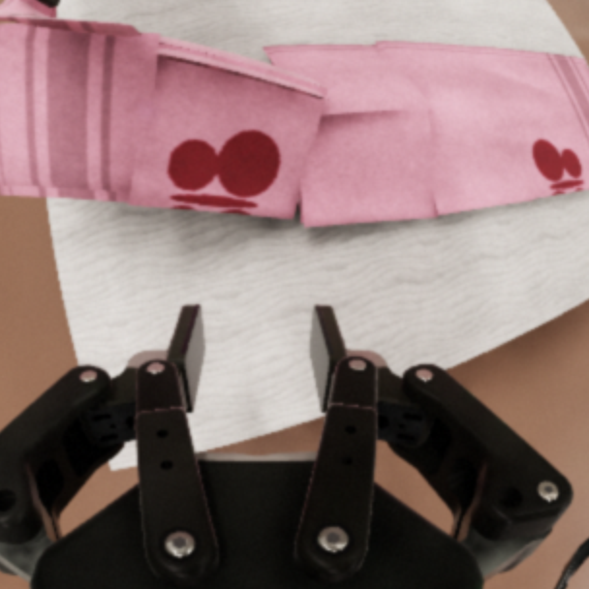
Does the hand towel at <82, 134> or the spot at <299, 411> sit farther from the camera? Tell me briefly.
Farther: the spot at <299, 411>
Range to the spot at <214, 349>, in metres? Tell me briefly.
It's 0.215 m away.
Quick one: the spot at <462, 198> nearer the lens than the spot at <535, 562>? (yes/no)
Yes
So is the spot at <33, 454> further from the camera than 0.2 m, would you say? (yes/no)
No
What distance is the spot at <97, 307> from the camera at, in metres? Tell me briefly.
I'd estimate 0.208 m.
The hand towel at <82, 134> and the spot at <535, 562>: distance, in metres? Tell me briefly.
It comes to 0.530 m.
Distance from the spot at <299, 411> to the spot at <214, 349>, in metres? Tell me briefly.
0.059 m
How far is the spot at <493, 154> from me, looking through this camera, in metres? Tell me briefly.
I'd estimate 0.240 m.
